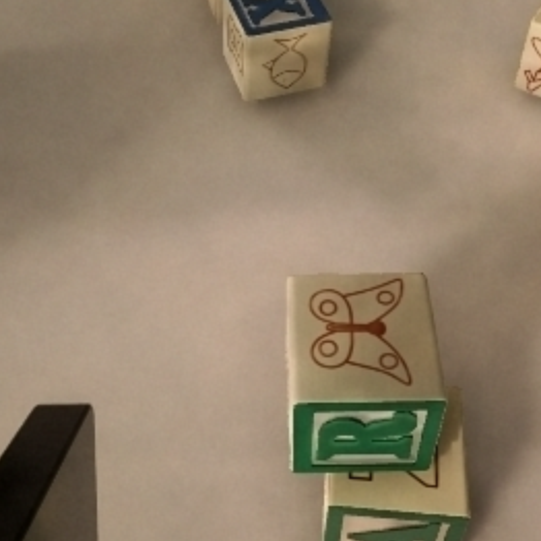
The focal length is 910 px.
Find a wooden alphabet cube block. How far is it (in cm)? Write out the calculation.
Position in the image: (387, 339)
Edge pixels: (367, 275), (367, 472)
Apparent size = 472 - 275 = 197 px
Real size ≈ 4.1 cm
Depth = focal length * real size / apparent size = 910 * 4.1 / 197 = 18.9 cm
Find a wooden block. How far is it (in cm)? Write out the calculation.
Position in the image: (411, 519)
Edge pixels: (326, 478), (466, 478)
Apparent size = 466 - 326 = 140 px
Real size ≈ 3.0 cm
Depth = focal length * real size / apparent size = 910 * 3.0 / 140 = 19.5 cm
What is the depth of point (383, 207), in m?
0.285
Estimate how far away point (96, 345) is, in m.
0.248
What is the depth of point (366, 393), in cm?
17.2
